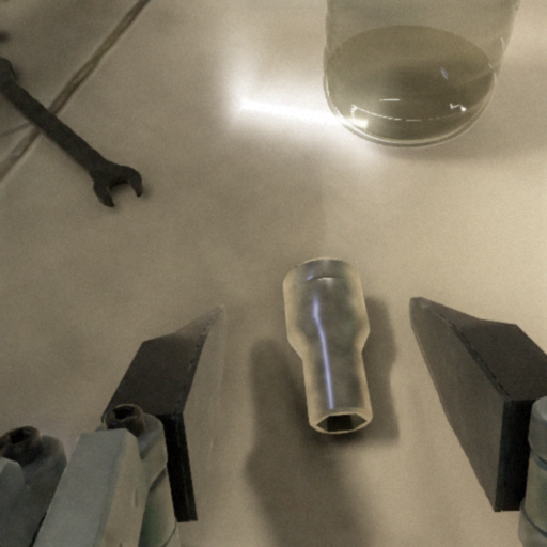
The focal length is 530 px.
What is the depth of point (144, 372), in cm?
9.2
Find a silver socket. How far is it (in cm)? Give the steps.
Pixel: (311, 323)
Opposite edges: (320, 257), (339, 432)
Span in the image = √((339 - 320)² + (432 - 257)²) = 176 px
Real span ≈ 4.4 cm
Depth = focal length · real span / span in the image = 530 · 4.4 / 176 = 13.2 cm
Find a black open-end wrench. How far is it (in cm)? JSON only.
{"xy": [110, 171], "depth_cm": 18.9}
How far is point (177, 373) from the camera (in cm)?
9.1
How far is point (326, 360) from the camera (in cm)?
12.5
